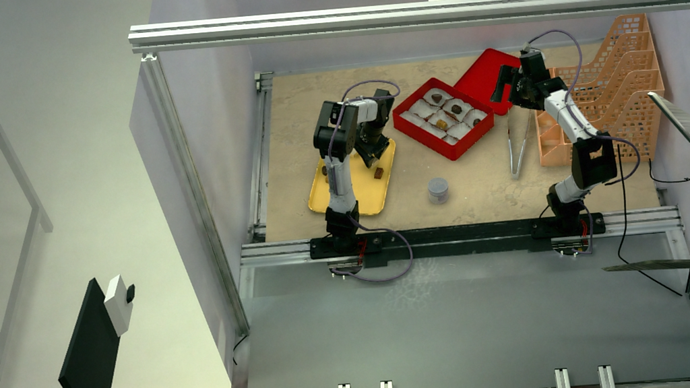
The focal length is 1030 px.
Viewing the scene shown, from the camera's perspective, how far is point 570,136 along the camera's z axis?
249.5 centimetres

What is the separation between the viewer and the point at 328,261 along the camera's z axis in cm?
283.5

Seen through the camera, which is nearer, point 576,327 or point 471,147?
point 576,327

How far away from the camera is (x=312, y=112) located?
3244 mm

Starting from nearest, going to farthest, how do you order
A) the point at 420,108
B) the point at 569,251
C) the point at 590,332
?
the point at 590,332, the point at 569,251, the point at 420,108

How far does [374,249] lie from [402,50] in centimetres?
82.7

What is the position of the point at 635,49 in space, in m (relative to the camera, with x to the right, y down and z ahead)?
(0.832, -0.414, 2.947)

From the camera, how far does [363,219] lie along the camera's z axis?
292.8cm

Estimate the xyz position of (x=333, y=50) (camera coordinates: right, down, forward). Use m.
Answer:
(-0.038, -0.469, 3.357)

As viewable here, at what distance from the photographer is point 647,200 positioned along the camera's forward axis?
2.850 metres

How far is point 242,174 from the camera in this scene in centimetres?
302.5

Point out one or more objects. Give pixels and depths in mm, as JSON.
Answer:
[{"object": "red box", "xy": [432, 143], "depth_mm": 3052}, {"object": "white paper cup", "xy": [421, 107], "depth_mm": 3198}, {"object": "orange plastic organizer rack", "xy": [646, 77], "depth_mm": 2812}]

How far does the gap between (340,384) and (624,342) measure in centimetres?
70.9

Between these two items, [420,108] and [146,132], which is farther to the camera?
[420,108]

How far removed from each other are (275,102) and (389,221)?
2.095ft

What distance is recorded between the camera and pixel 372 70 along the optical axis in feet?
10.967

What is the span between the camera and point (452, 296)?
2.703 m

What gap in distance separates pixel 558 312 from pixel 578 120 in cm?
50.5
